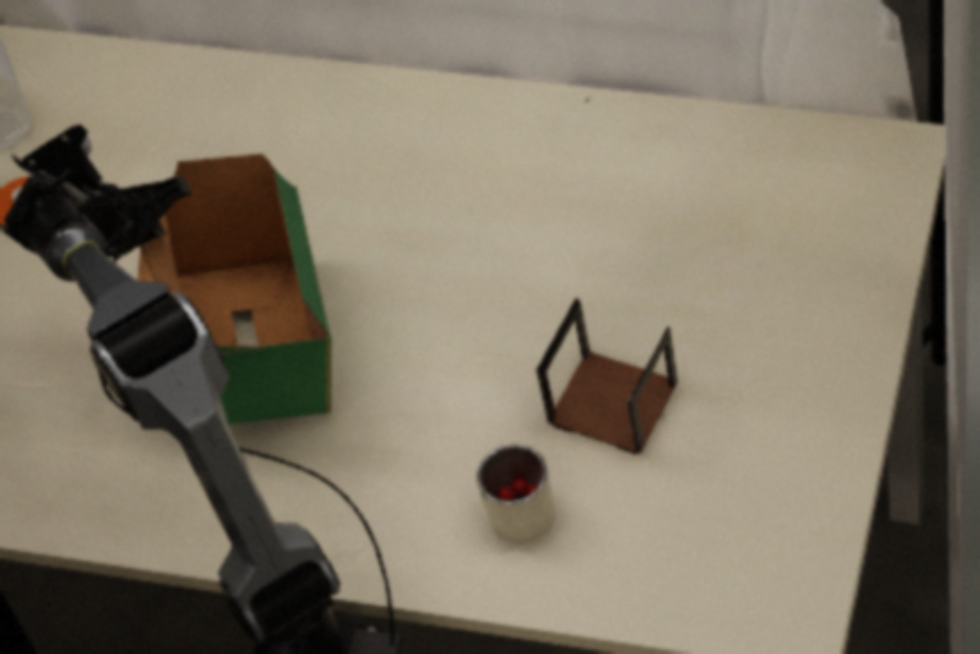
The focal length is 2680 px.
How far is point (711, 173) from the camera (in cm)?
295.2
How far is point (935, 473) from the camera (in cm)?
357.4
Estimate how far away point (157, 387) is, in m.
2.336
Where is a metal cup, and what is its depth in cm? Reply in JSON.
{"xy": [504, 468], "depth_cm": 270.2}
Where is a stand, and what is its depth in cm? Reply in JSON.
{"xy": [627, 409], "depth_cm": 277.5}
